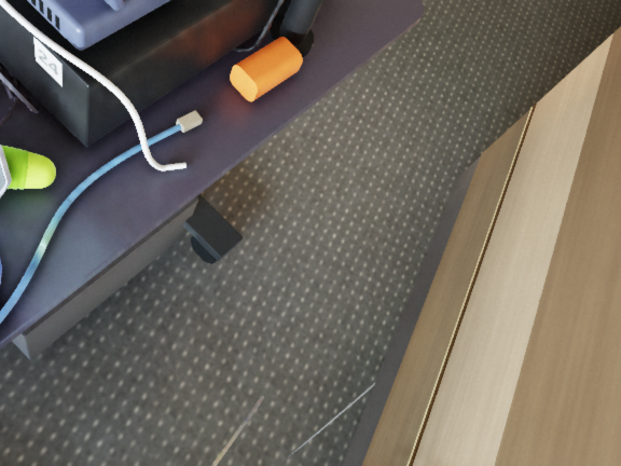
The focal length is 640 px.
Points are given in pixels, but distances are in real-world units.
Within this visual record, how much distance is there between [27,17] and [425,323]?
954 mm

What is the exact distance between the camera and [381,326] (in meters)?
1.406

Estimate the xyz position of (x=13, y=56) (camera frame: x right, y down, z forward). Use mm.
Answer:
(-237, -141, 514)

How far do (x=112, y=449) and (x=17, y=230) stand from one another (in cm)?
75.5

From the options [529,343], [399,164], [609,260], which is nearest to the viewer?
[609,260]

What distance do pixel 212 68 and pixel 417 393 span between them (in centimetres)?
69.5

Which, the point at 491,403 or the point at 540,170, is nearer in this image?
the point at 491,403

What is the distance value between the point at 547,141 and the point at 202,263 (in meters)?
0.719

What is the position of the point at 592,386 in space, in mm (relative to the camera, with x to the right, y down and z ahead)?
(293, 159, 659)

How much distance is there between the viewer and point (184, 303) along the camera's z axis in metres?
1.287

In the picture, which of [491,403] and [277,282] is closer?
[491,403]

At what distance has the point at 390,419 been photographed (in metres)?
1.141

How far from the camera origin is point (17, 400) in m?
1.124

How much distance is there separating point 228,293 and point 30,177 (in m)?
0.844

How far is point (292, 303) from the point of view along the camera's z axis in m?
1.361

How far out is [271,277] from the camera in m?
1.368

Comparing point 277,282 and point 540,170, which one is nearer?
point 540,170

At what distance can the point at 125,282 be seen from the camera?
49.37 inches

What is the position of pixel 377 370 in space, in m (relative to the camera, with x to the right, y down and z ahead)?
(0.144, 0.293, 1.362)

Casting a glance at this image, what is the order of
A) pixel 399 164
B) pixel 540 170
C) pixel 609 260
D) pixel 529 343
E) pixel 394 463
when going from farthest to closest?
pixel 399 164 → pixel 540 170 → pixel 394 463 → pixel 529 343 → pixel 609 260

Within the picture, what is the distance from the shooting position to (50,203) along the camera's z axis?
520 mm

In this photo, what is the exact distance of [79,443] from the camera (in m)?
1.128

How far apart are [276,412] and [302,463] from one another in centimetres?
10.8
